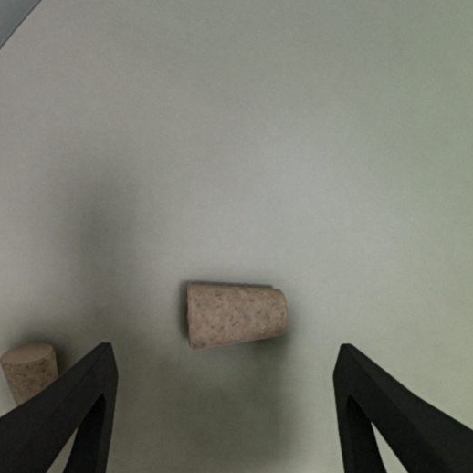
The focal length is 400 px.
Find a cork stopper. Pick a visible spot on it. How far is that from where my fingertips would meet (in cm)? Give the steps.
Where the fingertips would meet: at (226, 360), depth ≈ 11.2 cm
Cork stopper: at (259, 305), depth ≈ 13.0 cm
Ahead = object depth − fingertip depth = 13.0 − 11.2 = 1.8 cm
Right of the fingertips ≈ 1.2 cm
Down from the fingertips ≈ -1.5 cm
Straight-line distance = √(ahead² + right² + down²) = √(1.8² + 1.2² + (-1.5)²) = 2.6 cm
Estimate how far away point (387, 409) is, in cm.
7.5
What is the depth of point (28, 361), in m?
0.132
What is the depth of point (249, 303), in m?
0.130
